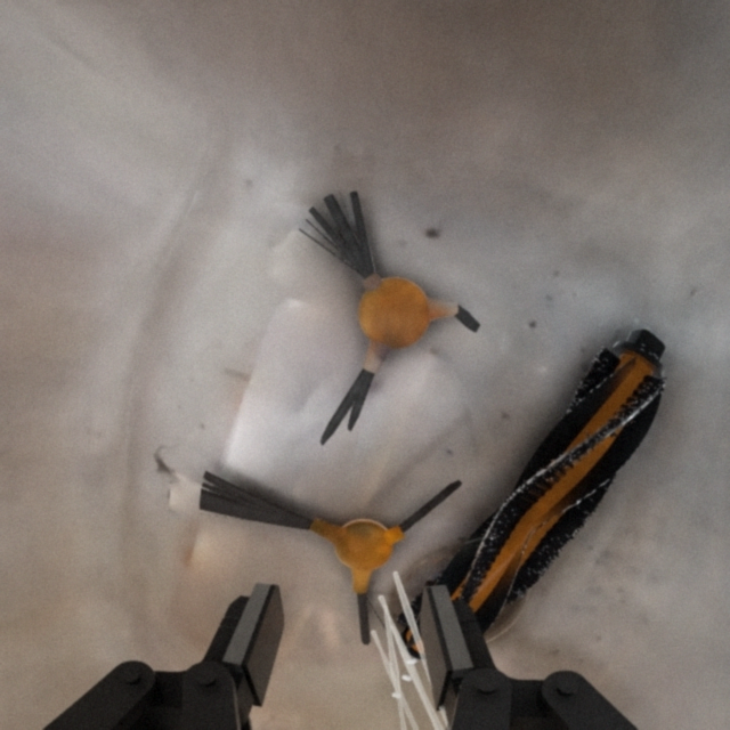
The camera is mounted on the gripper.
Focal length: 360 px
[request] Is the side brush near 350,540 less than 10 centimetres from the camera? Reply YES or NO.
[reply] NO.
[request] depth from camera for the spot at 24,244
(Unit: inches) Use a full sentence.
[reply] The range from the camera to the spot at 24,244 is 3.2 inches.
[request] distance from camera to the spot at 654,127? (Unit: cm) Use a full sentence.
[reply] Relative to the camera, the spot at 654,127 sits at a depth of 6.2 centimetres.
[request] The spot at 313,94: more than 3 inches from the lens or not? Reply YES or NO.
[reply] YES.
